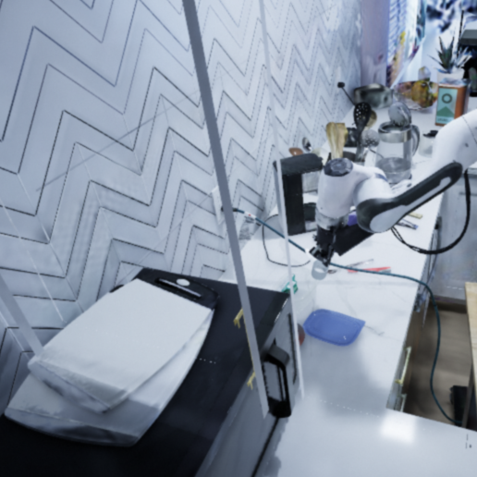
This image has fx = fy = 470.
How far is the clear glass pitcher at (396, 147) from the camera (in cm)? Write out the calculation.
Actual size ≈ 32.0 cm
Endpoints: (393, 182), (402, 102)
Size in the image = √((402 - 393)² + (182 - 102)²) = 81 px
Distance from the camera = focal length · actual size / size in the image = 470 · 32.0 / 81 = 185.7 cm
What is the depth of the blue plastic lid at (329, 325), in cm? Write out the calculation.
Actual size ≈ 16.1 cm
Endpoints: (306, 318), (358, 335)
Size in the image = √((358 - 306)² + (335 - 318)²) = 55 px
Distance from the camera = focal length · actual size / size in the image = 470 · 16.1 / 55 = 137.6 cm
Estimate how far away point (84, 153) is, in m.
0.951
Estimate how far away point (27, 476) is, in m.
0.688
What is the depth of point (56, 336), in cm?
89.4
